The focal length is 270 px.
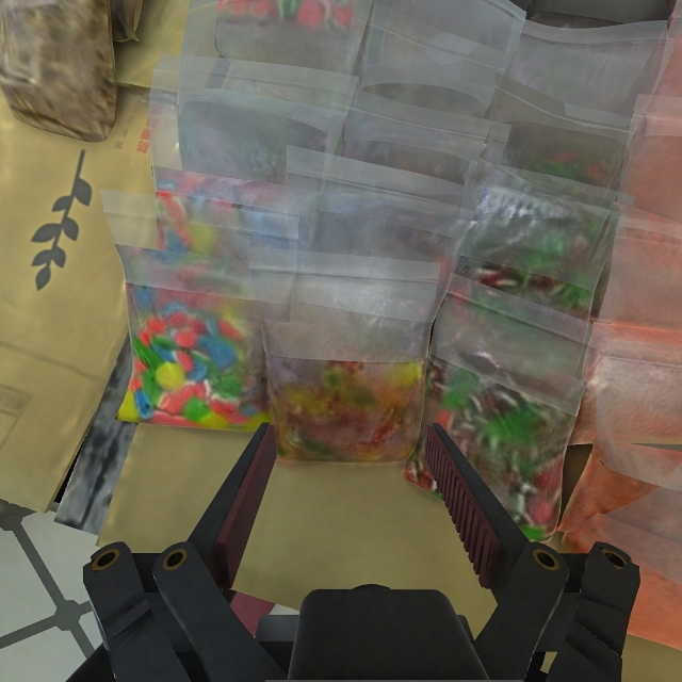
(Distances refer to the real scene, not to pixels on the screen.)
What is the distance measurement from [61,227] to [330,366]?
0.35 meters

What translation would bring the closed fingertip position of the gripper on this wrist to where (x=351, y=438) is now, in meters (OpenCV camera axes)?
(0.003, 0.029, 0.061)

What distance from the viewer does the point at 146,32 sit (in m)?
0.32

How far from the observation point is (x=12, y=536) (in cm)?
100.9

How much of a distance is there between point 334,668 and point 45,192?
0.48m

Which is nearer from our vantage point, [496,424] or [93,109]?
[496,424]

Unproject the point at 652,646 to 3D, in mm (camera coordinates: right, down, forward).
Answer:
(259, 253, 228)

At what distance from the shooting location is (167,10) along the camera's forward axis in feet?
1.06

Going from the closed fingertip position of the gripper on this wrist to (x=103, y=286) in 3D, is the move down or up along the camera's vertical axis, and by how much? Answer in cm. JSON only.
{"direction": "up", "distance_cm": 11.2}

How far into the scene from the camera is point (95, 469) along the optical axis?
0.26 meters

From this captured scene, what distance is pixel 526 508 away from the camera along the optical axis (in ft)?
0.71

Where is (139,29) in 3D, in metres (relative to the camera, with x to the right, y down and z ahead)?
(-0.234, -0.361, 0.318)

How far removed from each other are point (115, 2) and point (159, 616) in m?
0.51

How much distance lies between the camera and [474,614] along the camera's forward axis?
0.763ft

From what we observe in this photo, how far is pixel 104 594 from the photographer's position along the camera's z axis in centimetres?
7.0

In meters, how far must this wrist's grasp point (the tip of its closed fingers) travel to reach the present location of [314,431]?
0.07

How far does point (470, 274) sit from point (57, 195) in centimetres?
45.2

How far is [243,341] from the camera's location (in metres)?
0.23

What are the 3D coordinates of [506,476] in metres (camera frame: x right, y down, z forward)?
(0.135, 0.111, 0.224)

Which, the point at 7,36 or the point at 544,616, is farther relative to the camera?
the point at 7,36

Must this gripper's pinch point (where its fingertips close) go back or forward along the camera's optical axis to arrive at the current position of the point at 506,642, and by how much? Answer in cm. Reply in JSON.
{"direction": "back", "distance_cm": 11.1}

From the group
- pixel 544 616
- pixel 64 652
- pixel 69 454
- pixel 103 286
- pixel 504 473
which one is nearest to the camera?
pixel 544 616

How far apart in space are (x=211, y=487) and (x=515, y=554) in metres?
0.25

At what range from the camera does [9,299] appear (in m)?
0.30

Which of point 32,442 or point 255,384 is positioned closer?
point 255,384

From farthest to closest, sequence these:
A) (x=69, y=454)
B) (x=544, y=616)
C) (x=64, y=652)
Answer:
1. (x=64, y=652)
2. (x=69, y=454)
3. (x=544, y=616)

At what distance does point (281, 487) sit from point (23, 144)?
0.48 meters
